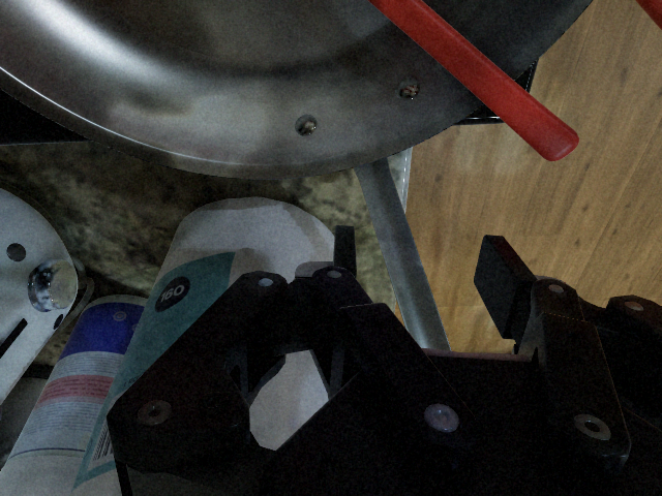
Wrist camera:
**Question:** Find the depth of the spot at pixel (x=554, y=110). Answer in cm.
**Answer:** 123.4 centimetres

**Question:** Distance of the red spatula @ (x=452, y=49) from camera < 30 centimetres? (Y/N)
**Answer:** Y

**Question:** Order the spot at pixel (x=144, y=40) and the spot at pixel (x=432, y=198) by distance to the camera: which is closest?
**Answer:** the spot at pixel (x=144, y=40)

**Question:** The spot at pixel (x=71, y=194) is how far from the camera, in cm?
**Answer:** 36.6 centimetres

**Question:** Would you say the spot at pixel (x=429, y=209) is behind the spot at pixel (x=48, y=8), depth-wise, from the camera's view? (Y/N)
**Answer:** Y

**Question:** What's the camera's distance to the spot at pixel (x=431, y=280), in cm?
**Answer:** 169.4 centimetres

